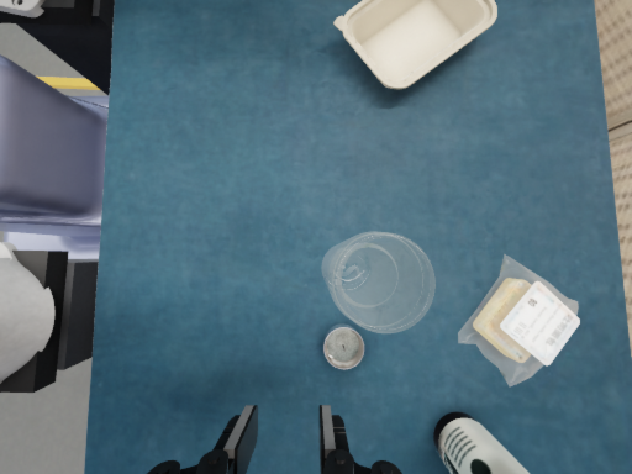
Is it more than 0.2 meters from the camera to the small round disc at pixel (342,336)? Reply YES or NO.
Answer:
YES.
If you stretched a string from the clear cylindrical container at pixel (367,282) straight to the small round disc at pixel (342,336), how long would it be? No need to be exact.
Answer:
0.08 meters.
Depth to the clear cylindrical container at pixel (367,282), please. No need to be exact.
Answer:
0.30 meters.
How far away from the viewer does the spot at pixel (405,68) sit? No need to be exact.
Answer:
0.35 meters.
In terms of distance to the camera, which is greater: the spot at pixel (449,414) or the spot at pixel (68,57)?
Answer:
The spot at pixel (68,57).
Distance from the spot at pixel (15,312) to the spot at pixel (68,57)? No need to be exact.
Answer:
0.45 meters.
Where along the depth axis is the spot at pixel (521,301), counting from the camera? No need to be exact.
Answer:
0.28 meters.
How far does the spot at pixel (74,295) lie from the point of view of this shot? No need to be exact.
Answer:
0.33 meters.
